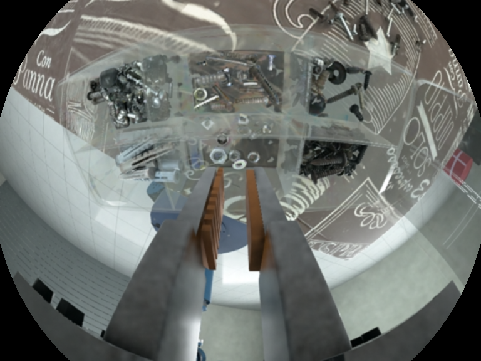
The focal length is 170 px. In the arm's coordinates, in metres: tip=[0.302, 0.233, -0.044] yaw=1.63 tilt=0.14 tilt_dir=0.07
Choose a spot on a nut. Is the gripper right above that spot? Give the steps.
Nut: at (224, 154)
Where the gripper would land: (236, 145)
Gap right in the picture ≈ -0.007 m
Gap up in the picture ≈ -0.005 m
Picture right, in the arm's axes = (cos(yaw), sin(yaw)) = (cos(1.63), sin(1.63)) = (-0.059, 0.998)
Picture up, in the arm's axes = (-sin(yaw), cos(yaw)) = (-0.998, -0.059)
Move = gap right × picture right + gap up × picture up = -0.007 × (-0.059, 0.998) + (-0.005) × (-0.998, -0.059) = (0.005, -0.007) m
New position = tip + move = (0.302, 0.233) + (0.005, -0.007) = (0.307, 0.226) m
Distance to move = √(0.005² + (-0.007)²) = 0.009 m
Lined up (within 0.02 m)? 0.009 < 0.02, so yes
